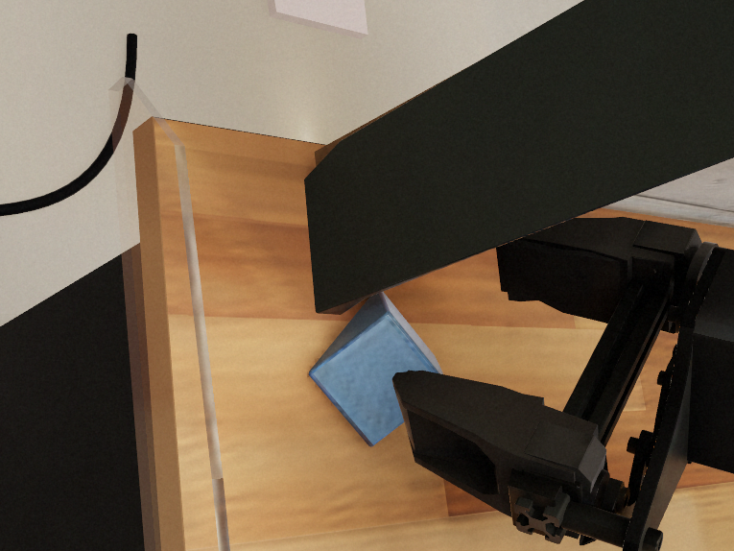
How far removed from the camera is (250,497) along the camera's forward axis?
28.1cm

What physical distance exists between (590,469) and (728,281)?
0.05 metres

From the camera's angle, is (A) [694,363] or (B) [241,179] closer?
(A) [694,363]

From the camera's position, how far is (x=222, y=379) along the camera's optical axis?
285 millimetres

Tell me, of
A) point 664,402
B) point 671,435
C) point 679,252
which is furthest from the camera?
point 679,252

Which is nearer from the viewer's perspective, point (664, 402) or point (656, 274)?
point (664, 402)

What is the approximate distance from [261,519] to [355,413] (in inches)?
1.64

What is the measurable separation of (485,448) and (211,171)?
11.4cm

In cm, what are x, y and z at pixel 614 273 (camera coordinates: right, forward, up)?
(6.4, 28.0, 0.1)

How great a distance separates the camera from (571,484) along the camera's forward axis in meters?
0.23

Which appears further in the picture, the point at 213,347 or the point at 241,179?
the point at 241,179

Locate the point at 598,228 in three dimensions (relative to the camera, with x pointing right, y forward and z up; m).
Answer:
(0.061, 0.287, 0.012)

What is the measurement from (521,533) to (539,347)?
6.3 centimetres

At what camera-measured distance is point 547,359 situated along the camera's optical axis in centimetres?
36.7

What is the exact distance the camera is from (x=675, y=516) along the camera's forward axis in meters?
0.39

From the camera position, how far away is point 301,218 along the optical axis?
0.32m

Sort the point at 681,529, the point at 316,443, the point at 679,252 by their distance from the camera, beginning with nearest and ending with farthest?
the point at 679,252 < the point at 316,443 < the point at 681,529

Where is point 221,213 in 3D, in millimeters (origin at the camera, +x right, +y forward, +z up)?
(-40, 299, 17)

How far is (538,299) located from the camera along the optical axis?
0.30 m

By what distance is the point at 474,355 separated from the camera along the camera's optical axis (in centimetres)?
34.6

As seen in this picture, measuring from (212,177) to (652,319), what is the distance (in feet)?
0.41

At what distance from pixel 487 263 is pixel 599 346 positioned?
10.0 centimetres

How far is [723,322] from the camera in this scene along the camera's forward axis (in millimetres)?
224
